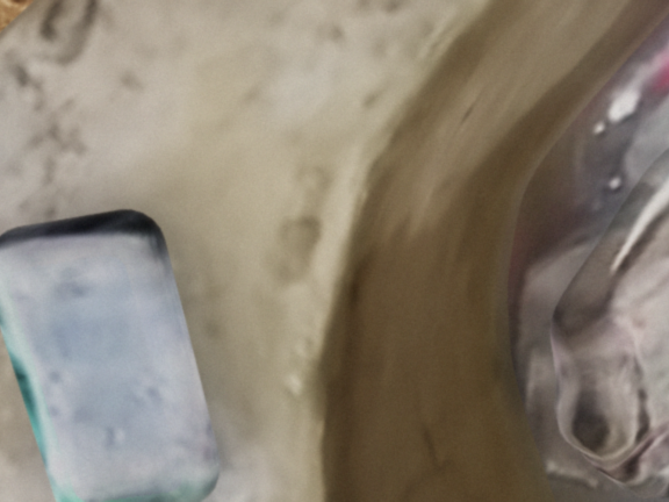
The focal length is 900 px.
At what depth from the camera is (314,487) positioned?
0.192m

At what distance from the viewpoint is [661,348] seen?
23.5 centimetres

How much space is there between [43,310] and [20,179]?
0.087ft

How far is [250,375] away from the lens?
0.184m

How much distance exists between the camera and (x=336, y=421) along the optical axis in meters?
0.192

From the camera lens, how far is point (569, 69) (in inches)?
8.09

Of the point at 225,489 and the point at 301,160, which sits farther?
the point at 225,489

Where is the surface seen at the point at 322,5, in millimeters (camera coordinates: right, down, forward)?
(-2, -44, 160)

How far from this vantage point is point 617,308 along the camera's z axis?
235 millimetres

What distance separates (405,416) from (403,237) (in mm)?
47

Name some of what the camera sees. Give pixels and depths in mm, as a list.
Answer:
- light blue soap bar (94,420): 173 mm

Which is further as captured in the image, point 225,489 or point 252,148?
point 225,489

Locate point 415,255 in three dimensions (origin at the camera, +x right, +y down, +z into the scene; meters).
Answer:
(0.018, 0.001, 0.199)

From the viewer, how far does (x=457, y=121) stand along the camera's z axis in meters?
0.183

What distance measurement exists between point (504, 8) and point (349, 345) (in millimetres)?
74

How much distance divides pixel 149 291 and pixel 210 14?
0.051 meters

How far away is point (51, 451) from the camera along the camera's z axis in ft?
0.577

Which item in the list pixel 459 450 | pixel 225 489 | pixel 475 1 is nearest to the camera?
pixel 475 1
